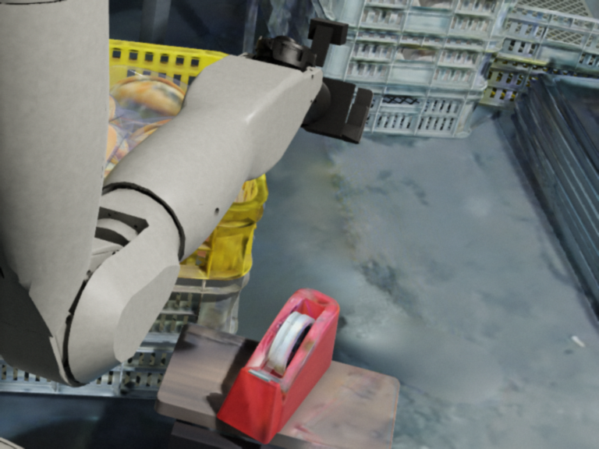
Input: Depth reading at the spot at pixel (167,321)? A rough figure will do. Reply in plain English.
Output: The spot at pixel (167,321) sits about 5 feet away.
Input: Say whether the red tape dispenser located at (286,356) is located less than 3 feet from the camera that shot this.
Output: No
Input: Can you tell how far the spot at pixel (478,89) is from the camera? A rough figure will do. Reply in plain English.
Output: Around 8 feet.
